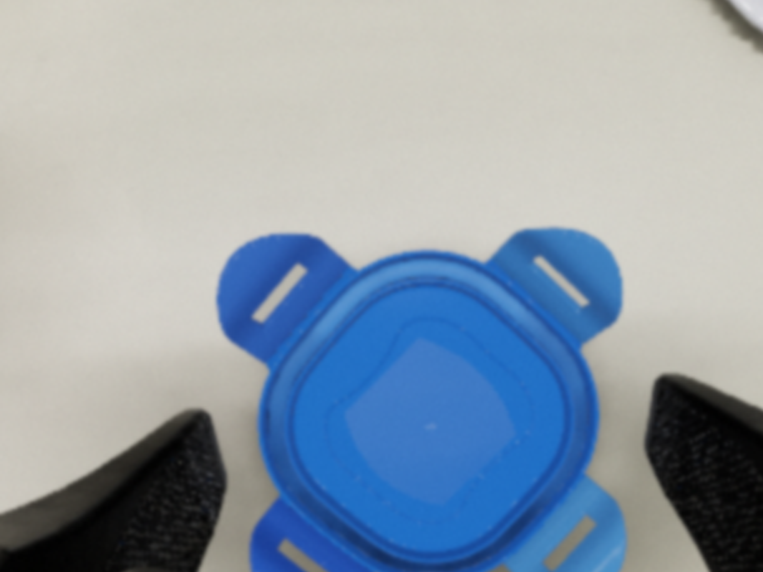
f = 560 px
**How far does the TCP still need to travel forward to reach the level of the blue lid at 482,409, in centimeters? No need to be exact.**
The along-axis distance from the fingertips to the blue lid at 482,409 works out to 2 centimeters.

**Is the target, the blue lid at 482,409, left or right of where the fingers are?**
In this image, the blue lid at 482,409 sits on the gripper's right.

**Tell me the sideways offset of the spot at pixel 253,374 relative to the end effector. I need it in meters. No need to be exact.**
Relative to the jaws, the side-to-side position of the spot at pixel 253,374 is 0.05 meters left.

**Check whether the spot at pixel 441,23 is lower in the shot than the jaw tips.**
No.

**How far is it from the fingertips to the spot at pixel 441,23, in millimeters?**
Measured from the fingertips, the spot at pixel 441,23 is 112 millimeters away.

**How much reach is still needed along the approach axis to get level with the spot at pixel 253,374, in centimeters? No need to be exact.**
Depth-wise, along the approach, the spot at pixel 253,374 lies in front of the fingers by 3 centimeters.

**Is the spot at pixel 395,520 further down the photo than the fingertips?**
Yes.

